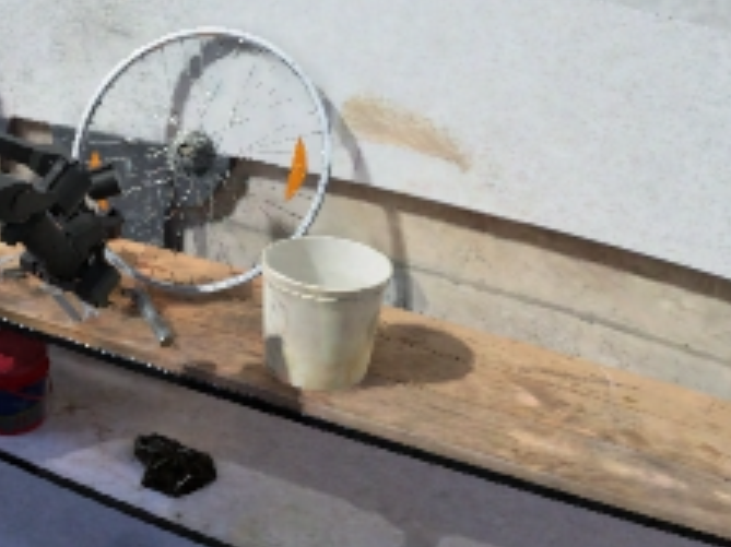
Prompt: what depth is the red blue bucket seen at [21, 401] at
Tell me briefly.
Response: Its depth is about 168 cm.

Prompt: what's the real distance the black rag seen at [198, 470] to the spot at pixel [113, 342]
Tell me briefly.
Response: Best guess: 41 cm.

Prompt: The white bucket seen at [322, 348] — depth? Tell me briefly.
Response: 131 cm or so.

